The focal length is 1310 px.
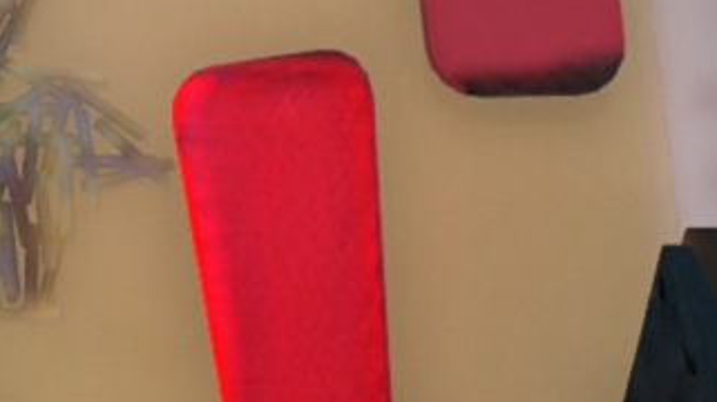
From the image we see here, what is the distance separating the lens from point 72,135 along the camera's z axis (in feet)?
0.479

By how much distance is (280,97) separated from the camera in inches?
5.45

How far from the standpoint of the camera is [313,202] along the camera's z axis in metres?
0.139

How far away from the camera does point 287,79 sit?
139 mm

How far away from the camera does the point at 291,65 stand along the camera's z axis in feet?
0.459

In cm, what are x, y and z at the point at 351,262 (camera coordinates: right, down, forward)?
(-0.1, 0.7, 14.0)

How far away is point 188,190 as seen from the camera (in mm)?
138

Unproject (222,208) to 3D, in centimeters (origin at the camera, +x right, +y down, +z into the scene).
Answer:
(-1.5, 0.1, 13.8)

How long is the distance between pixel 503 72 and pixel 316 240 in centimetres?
2.7

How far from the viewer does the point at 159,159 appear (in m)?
0.147

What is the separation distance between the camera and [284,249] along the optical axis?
0.139 meters

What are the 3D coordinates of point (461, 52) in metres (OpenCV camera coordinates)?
(0.011, -0.016, 0.141)

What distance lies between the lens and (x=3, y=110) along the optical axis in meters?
0.145
